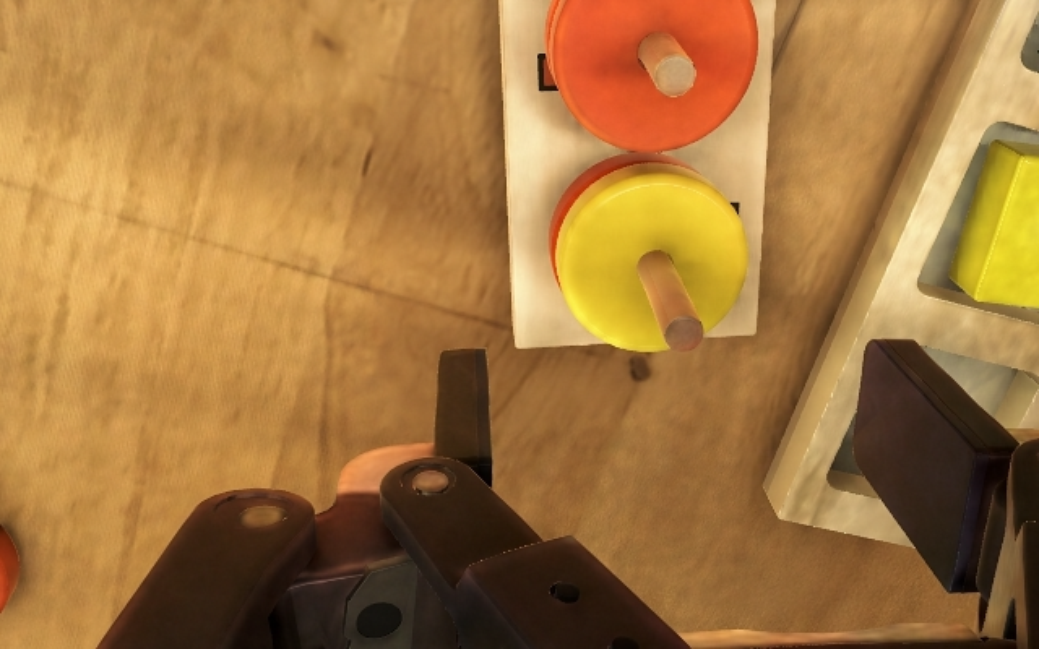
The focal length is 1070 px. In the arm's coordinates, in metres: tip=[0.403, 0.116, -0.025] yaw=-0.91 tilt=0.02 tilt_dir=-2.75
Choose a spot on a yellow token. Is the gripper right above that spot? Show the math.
Yellow token: pixel (616, 300)
Where the gripper would land: (627, 295)
Error right in the picture: about -0.002 m
Error up in the picture: about -0.001 m
Picture right, in the arm's axes = (cos(yaw), sin(yaw)) = (cos(-0.91), sin(-0.91)) = (0.614, -0.790)
Picture up, in the arm's axes = (-sin(yaw), cos(yaw)) = (0.790, 0.614)
Move = error right * picture right + error up * picture up = -0.002 * (0.614, -0.790) + (-0.001) * (0.790, 0.614) = (-0.002, 0.001) m
Target = tip + move = (0.403, 0.116) + (-0.002, 0.001) = (0.401, 0.117) m
Length of the move = sqrt((-0.002)^2 + 0.001^2) = 0.002 m
Lined up (within 0.02 m)? 0.002 < 0.02, so yes
